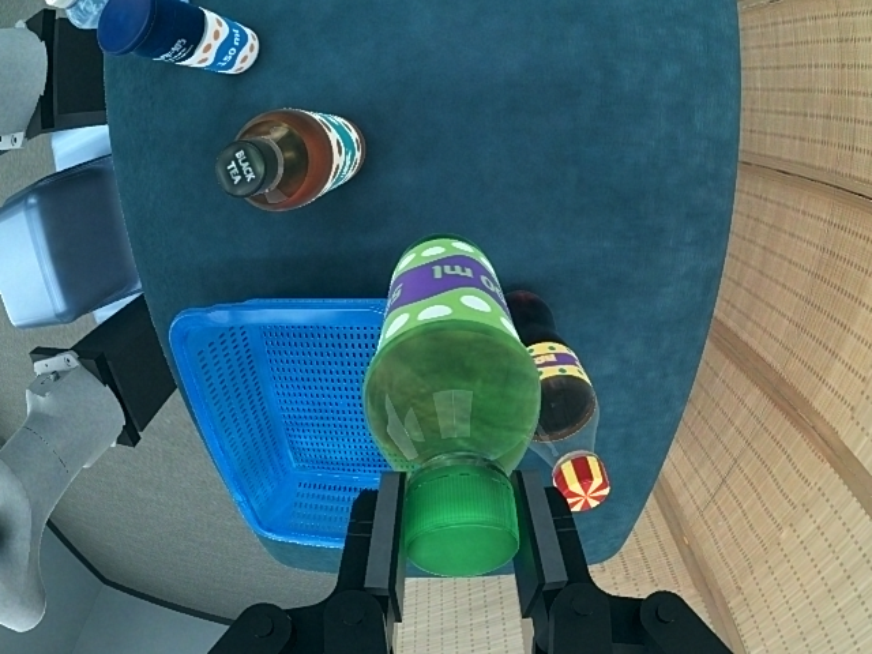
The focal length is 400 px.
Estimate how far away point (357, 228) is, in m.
0.37
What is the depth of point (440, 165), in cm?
34.7
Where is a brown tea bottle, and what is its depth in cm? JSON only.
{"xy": [311, 169], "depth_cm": 20.3}
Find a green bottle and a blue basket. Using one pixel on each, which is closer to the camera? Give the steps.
Green bottle: at (442, 401), depth ≈ 11.2 cm
Blue basket: at (190, 331), depth ≈ 31.7 cm
Comparison: 11.2 < 31.7
Closer: green bottle
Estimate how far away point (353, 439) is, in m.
0.50
